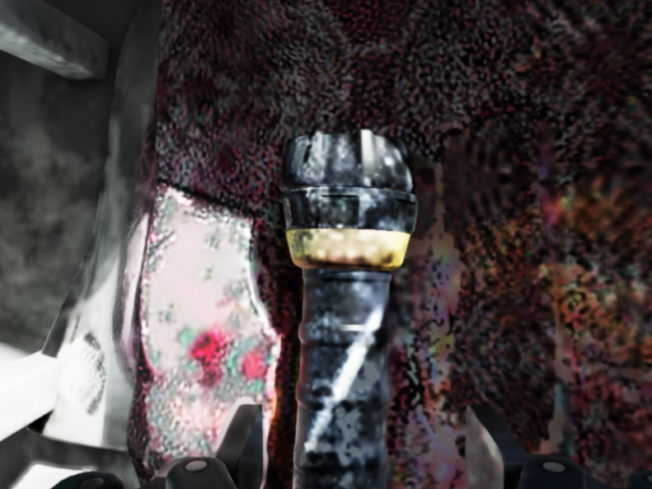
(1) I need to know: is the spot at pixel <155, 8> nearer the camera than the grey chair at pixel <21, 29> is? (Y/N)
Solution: N
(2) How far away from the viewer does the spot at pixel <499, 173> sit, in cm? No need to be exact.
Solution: 30
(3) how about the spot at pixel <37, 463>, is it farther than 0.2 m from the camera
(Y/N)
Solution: Y
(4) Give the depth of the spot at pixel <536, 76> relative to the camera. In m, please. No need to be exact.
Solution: 0.28
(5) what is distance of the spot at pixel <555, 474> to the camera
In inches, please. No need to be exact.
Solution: 4
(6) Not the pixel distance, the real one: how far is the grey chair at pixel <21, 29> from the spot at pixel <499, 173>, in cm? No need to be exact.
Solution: 29
